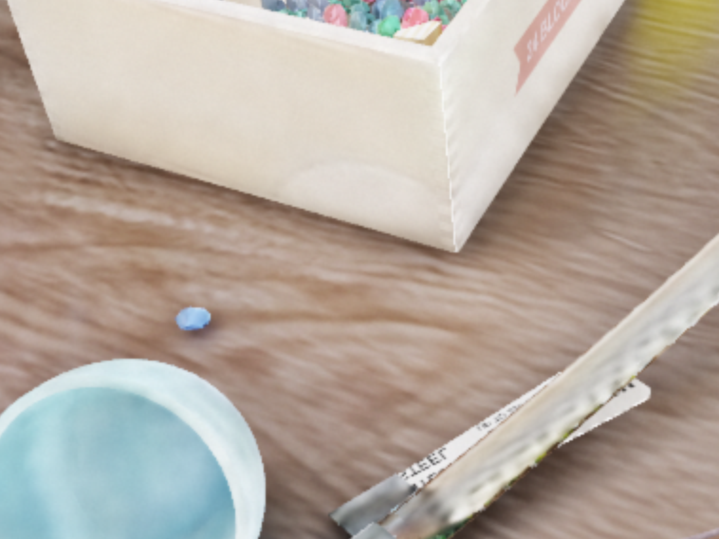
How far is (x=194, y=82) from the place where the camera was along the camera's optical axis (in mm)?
371

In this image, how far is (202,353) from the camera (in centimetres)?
35.3

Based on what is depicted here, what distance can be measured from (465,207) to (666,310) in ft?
0.23

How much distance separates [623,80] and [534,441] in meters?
0.15

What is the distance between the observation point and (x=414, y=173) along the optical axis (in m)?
0.35

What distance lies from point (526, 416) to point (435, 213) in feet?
0.24

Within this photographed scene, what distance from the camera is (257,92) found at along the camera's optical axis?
0.36 meters

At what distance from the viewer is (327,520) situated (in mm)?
312

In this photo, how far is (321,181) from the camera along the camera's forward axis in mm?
373

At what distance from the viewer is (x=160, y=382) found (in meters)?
0.27

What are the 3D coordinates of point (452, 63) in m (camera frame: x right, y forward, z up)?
(0.022, 0.329, 0.048)

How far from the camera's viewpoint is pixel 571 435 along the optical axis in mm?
315

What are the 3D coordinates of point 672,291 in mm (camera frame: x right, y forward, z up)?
(70, 315, -5)

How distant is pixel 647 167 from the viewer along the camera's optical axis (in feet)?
1.26

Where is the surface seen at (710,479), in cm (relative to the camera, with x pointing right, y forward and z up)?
(7.8, 30.8, -4.6)
